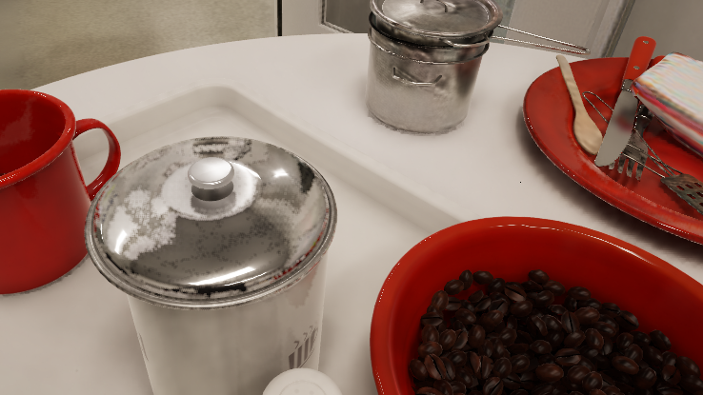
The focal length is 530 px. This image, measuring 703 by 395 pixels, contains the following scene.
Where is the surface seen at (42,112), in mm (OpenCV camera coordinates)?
(-176, -48, 289)

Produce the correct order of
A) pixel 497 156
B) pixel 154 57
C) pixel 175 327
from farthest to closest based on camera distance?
pixel 154 57, pixel 497 156, pixel 175 327

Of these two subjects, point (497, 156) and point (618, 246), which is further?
point (497, 156)

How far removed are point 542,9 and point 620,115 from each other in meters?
0.779

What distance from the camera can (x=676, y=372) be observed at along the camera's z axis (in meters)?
0.247

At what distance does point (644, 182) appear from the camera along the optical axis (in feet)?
1.331

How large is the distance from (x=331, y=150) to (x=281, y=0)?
4.983 feet

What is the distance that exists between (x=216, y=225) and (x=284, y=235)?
0.077ft

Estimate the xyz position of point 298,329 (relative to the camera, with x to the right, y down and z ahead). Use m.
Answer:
(-0.020, 0.050, 0.202)

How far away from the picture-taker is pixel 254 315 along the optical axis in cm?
17.8

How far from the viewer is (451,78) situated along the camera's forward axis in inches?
15.95

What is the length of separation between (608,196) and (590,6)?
86.0 centimetres

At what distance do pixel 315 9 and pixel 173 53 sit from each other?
1138 millimetres

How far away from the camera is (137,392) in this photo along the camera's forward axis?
246 millimetres

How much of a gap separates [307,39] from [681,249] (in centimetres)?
38.4

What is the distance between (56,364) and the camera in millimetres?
252

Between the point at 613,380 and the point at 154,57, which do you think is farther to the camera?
the point at 154,57

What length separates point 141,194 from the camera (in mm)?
191

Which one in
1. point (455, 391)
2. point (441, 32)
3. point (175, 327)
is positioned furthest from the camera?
point (441, 32)

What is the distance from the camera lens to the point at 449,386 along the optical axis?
230mm

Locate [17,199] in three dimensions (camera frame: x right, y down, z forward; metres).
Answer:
(-0.160, 0.001, 0.244)

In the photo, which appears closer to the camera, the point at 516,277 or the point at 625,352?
the point at 625,352

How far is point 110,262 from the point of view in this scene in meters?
0.174
